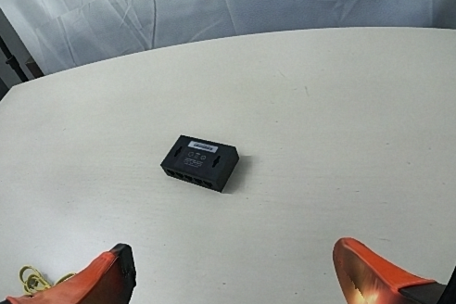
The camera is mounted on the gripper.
With the gripper opened to 0.1m, will the black network box near x=206, y=170 fit between the fingers? Write 1 for yes and 0 for no. Answer: 1
